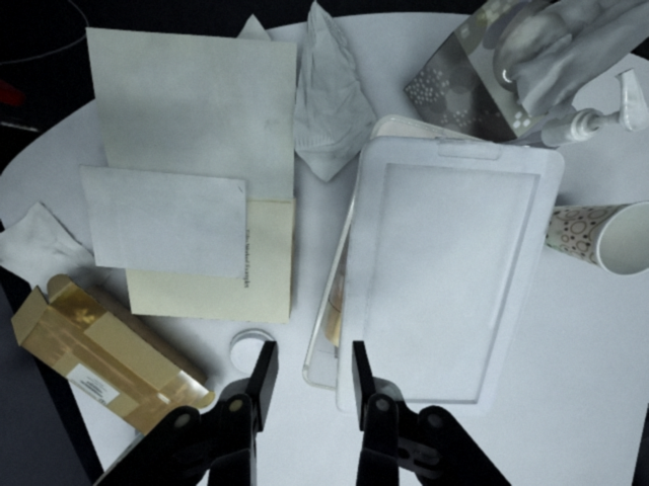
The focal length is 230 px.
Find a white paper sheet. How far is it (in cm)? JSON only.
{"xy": [127, 211], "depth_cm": 31.3}
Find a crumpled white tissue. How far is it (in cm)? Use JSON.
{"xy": [335, 130], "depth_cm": 29.7}
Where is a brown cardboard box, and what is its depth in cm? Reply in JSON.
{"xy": [129, 388], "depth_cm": 35.9}
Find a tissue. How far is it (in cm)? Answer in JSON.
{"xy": [566, 55], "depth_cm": 17.3}
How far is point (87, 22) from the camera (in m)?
0.891
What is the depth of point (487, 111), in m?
0.227
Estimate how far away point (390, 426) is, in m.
0.085
